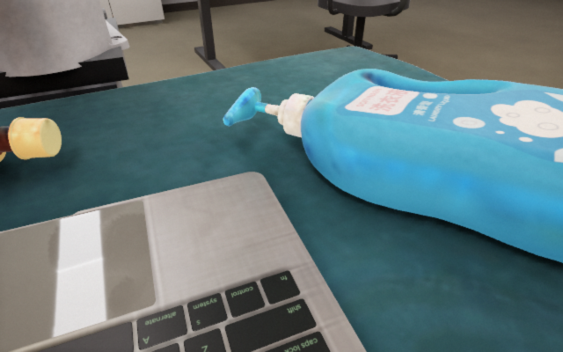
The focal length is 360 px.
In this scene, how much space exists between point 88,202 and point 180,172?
6.8cm

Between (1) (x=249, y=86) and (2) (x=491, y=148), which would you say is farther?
(1) (x=249, y=86)

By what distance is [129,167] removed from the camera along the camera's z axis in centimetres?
28.9

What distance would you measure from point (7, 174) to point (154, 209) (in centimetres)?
14.6

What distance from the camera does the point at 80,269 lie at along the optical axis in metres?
0.194

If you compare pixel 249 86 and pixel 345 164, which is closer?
pixel 345 164

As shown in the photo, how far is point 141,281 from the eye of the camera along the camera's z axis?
188 mm

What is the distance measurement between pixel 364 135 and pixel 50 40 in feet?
1.196

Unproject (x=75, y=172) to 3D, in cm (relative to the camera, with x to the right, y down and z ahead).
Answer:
(-16.5, -0.3, 28.5)

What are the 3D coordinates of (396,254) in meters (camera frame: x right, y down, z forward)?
(0.070, 0.048, 0.216)

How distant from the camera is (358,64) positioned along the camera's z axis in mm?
472

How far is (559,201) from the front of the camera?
18.5cm

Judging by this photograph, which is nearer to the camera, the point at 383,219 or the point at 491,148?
the point at 491,148

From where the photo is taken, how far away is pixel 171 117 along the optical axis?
357 millimetres

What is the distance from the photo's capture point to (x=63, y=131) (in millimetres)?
336

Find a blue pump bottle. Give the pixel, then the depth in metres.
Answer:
(451, 133), 0.208 metres

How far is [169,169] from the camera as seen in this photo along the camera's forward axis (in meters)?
0.287

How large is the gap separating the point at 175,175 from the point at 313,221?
0.117 meters
